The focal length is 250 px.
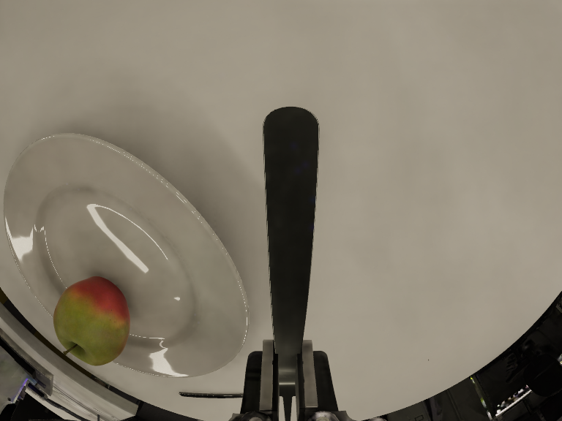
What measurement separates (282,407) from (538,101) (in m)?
0.500

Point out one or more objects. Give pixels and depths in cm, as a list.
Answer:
- white plate (104, 210): 14.8 cm
- silver fork (287, 139): 6.8 cm
- apple (90, 332): 12.3 cm

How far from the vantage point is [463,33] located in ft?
0.361

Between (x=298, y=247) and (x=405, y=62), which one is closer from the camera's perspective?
(x=298, y=247)

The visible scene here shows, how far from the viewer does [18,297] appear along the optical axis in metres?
0.214

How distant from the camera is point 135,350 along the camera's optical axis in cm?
20.3

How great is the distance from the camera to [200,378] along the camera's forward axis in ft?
0.847

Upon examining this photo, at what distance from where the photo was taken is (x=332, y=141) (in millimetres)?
145

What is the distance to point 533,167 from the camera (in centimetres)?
15.0

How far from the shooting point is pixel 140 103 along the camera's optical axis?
130 mm

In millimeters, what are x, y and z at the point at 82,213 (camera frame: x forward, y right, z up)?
(149, -153, -3)

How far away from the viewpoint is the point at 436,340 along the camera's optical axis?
242 mm

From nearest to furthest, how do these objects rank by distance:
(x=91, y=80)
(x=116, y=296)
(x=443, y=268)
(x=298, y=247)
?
(x=298, y=247)
(x=91, y=80)
(x=116, y=296)
(x=443, y=268)

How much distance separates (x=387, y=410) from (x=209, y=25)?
1.987 feet

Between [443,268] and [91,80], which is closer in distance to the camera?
[91,80]

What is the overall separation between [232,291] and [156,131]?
0.114 meters

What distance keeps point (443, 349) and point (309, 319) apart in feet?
0.742

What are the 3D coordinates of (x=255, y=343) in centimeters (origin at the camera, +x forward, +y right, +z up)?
(22.2, -2.5, -13.3)
